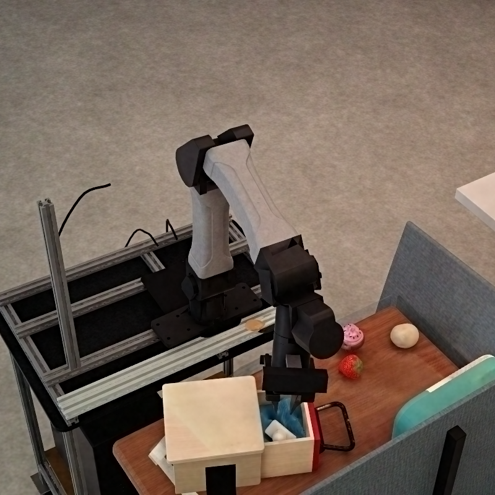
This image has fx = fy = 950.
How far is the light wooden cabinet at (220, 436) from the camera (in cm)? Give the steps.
Physical span ≈ 14.6 cm
Edges: (165, 442), (262, 433)
Apparent span = √((262 − 165)² + (442 − 433)²) = 97 px
Distance = focal length × physical span / apparent span = 950 × 14.6 / 97 = 143.0 cm
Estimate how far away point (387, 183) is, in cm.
320.3
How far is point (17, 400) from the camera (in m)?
2.398
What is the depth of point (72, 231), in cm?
288.2
